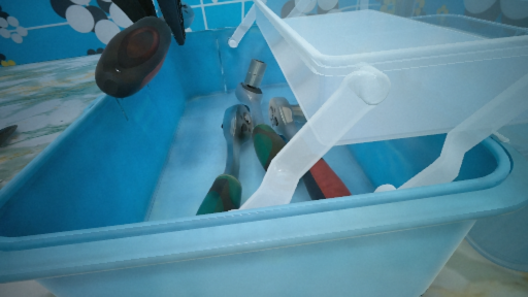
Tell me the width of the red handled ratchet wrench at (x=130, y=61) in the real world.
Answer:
Somewhere near 3 centimetres.
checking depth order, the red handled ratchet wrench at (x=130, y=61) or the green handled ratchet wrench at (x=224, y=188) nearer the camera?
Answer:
Looks like the red handled ratchet wrench.
